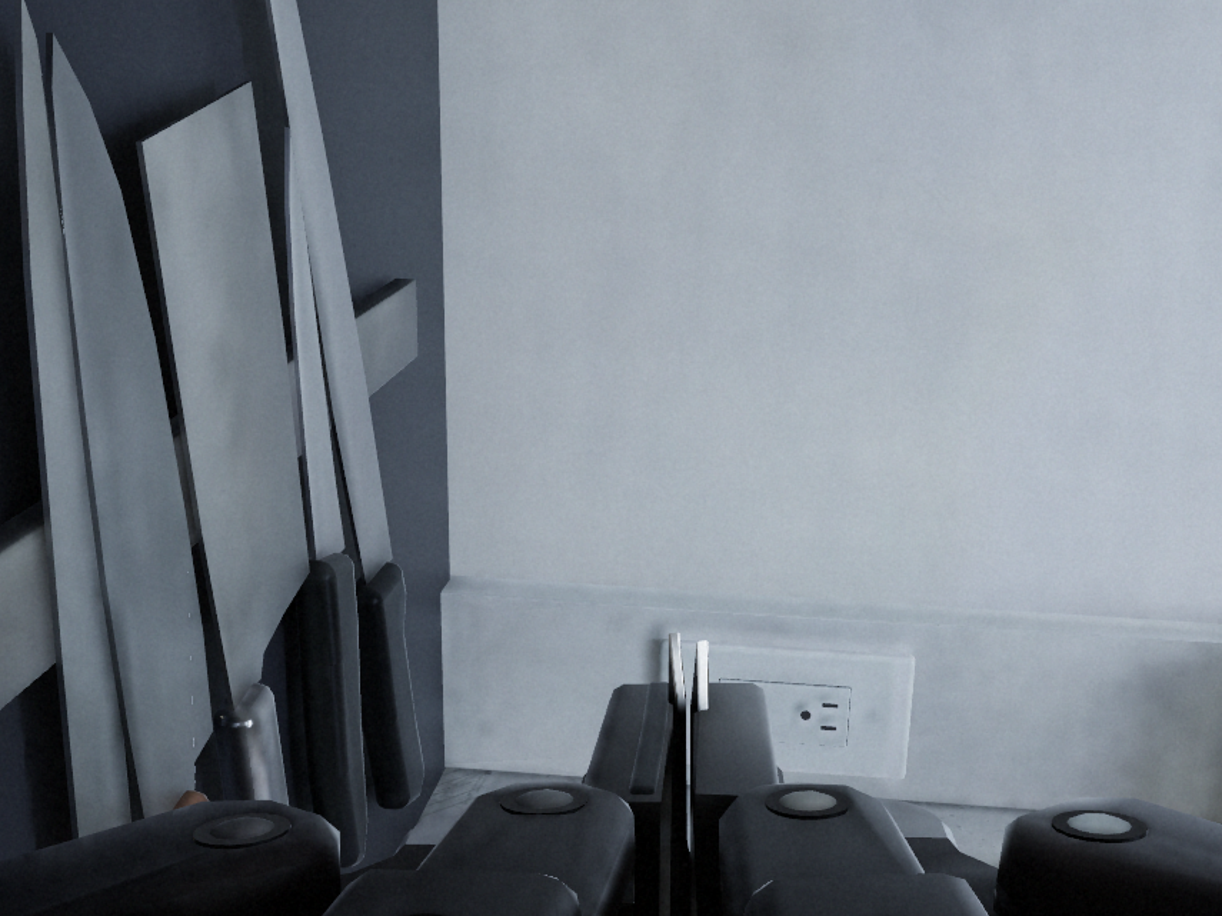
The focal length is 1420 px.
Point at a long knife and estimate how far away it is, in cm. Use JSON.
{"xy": [69, 520], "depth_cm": 32.7}
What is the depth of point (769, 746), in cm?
11.8
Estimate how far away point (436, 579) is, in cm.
71.4
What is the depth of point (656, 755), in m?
0.114
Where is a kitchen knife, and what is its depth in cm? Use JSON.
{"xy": [330, 613], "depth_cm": 50.0}
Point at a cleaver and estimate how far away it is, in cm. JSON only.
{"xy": [253, 528], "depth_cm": 43.7}
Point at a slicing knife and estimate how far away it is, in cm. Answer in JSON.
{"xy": [336, 335], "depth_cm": 50.6}
